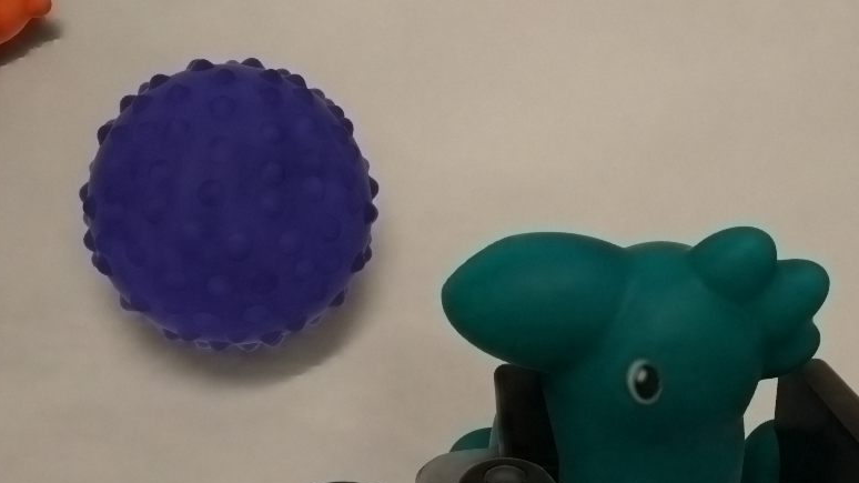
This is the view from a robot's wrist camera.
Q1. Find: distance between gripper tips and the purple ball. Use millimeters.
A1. About 137mm straight-line.

